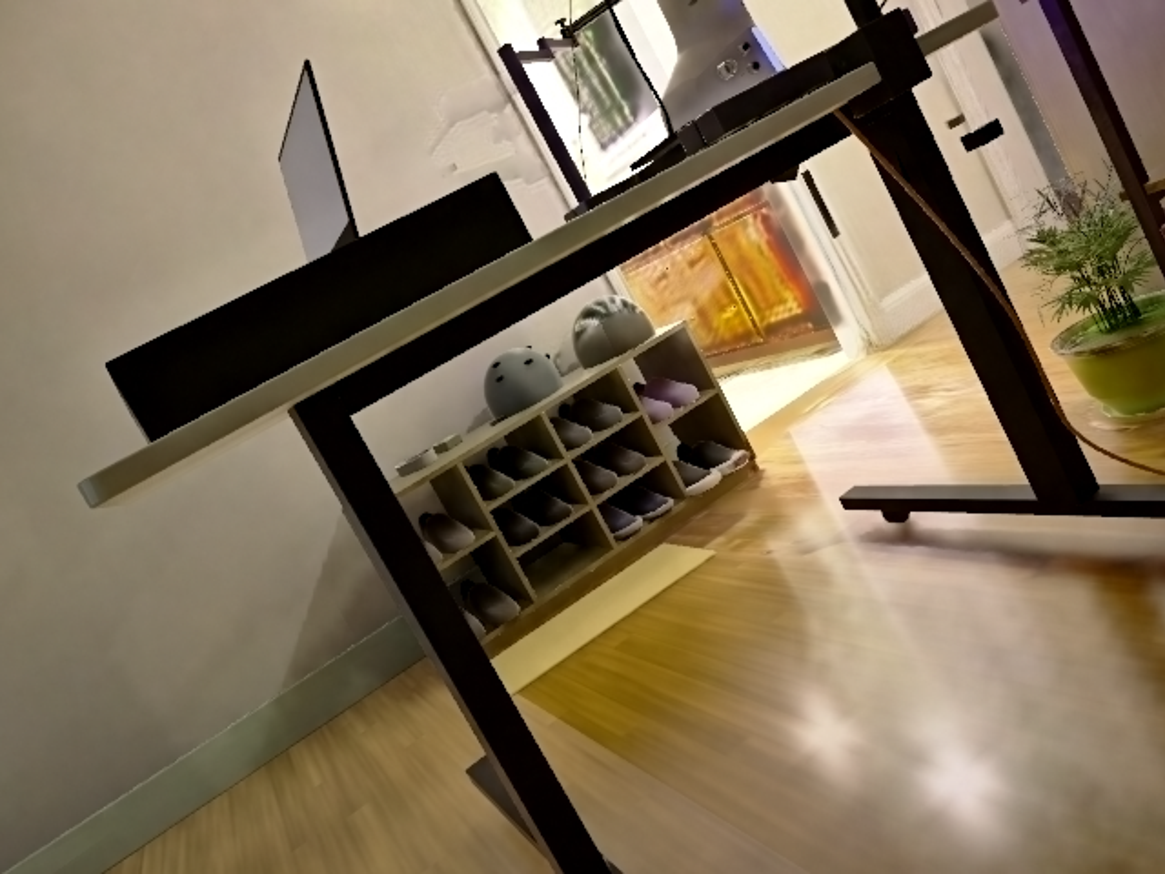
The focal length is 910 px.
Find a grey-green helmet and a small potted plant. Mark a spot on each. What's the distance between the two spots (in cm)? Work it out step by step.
Grey-green helmet: pixel (526, 370), depth ~ 237.8 cm
Small potted plant: pixel (1151, 368), depth ~ 154.3 cm
Gap across the image ~ 102.7 cm
Depth gap = 237.8 - 154.3 = 83.5 cm
Distance = sqrt(gap across the image**2 + depth gap**2) = sqrt(102.7**2 + 83.5**2) = 132.4 cm
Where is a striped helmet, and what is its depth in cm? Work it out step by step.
Pixel: (608, 323)
Edge pixels: (571, 345), (642, 309)
Size in pixels = sqrt((642 - 571)**2 + (345 - 309)**2) = 80 px
Real size ~ 22.0 cm
Distance = focal length * real size / size in pixels = 910 * 22.0 / 80 = 250.2 cm
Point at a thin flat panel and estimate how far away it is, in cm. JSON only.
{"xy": [324, 232], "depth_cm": 127.2}
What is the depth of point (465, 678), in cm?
99.7
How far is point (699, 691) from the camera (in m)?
1.529
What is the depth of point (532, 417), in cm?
227.6
